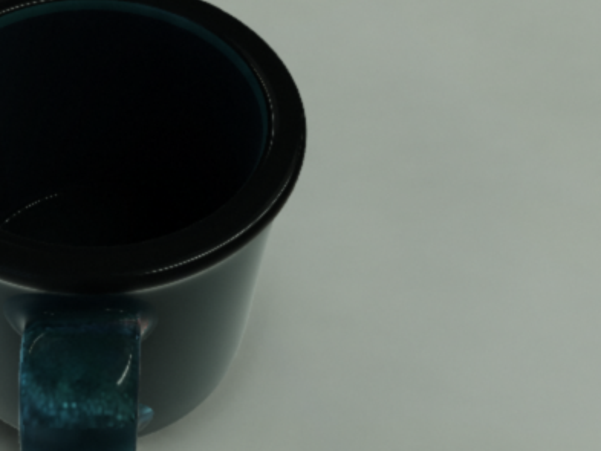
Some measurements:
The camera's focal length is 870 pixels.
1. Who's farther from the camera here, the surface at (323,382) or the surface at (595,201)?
That would be the surface at (595,201).
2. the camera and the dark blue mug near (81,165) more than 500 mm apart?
no
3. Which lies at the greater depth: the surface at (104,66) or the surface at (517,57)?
The surface at (517,57) is deeper.
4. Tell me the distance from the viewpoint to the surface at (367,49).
That's 378 mm.
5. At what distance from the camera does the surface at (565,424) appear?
About 282 mm.
